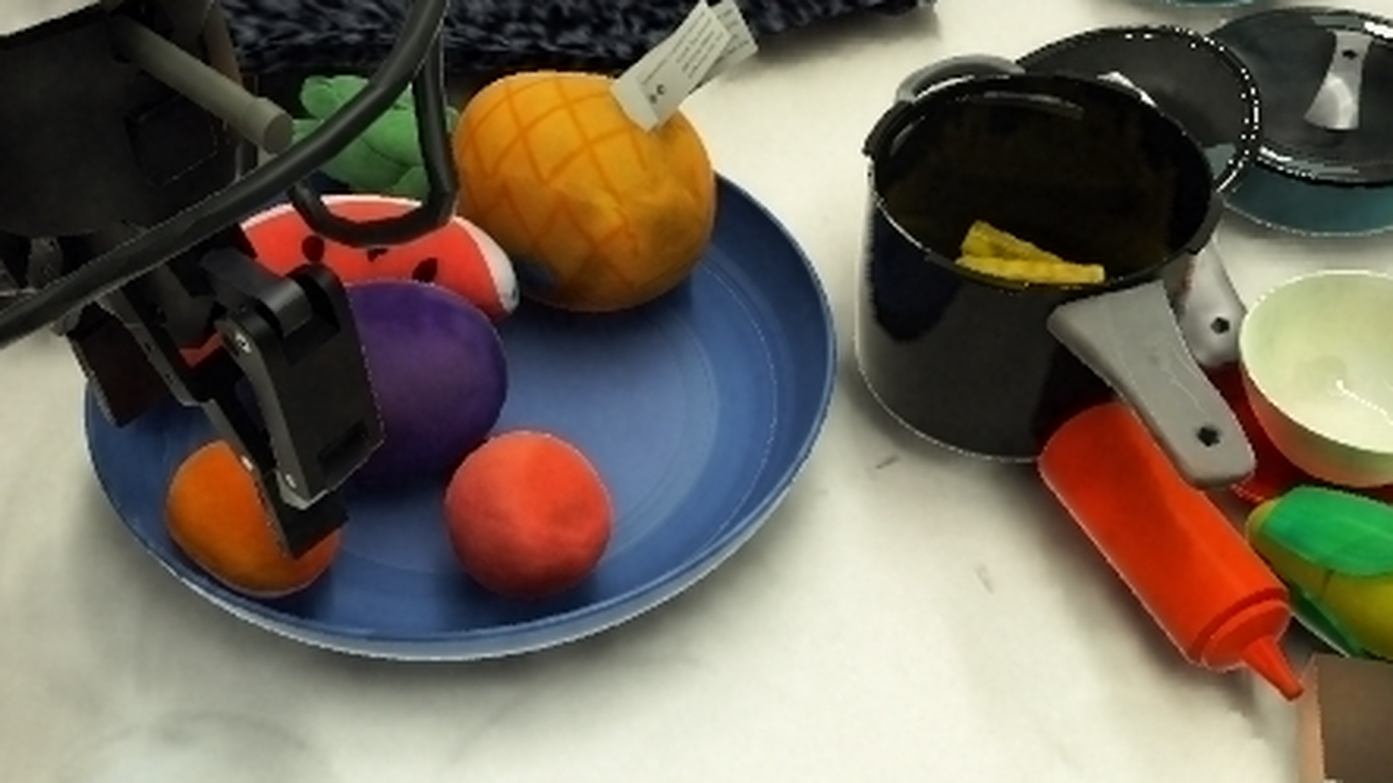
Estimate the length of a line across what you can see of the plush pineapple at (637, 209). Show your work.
Physical size ≈ 7.9 cm
Edges: (583, 72), (670, 289)
Size in pixels = √((670 − 583)² + (289 − 72)²) = 234 px
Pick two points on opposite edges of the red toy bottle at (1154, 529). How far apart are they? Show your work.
Physical size ≈ 11.0 cm
Edges: (1063, 425), (1298, 694)
Size in pixels = √((1298 − 1063)² + (694 − 425)²) = 357 px
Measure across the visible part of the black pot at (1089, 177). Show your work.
Physical size ≈ 10.5 cm
Edges: (858, 259), (1194, 277)
Size in pixels = √((1194 − 858)² + (277 − 259)²) = 336 px
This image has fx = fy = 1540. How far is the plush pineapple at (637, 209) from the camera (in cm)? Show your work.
Depth = focal length × physical size ÷ size in pixels = 1540 × 7.9 ÷ 234 = 52.0 cm
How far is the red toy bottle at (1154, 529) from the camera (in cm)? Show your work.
Depth = focal length × physical size ÷ size in pixels = 1540 × 11.0 ÷ 357 = 47.5 cm
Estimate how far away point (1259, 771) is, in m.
0.448
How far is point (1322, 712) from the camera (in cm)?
43.7
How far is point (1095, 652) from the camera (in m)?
0.476
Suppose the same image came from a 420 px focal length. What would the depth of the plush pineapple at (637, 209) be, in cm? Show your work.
Depth = focal length × physical size ÷ size in pixels = 420 × 7.9 ÷ 234 = 14.2 cm
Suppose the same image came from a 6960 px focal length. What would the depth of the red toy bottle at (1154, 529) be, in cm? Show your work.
Depth = focal length × physical size ÷ size in pixels = 6960 × 11.0 ÷ 357 = 214.5 cm
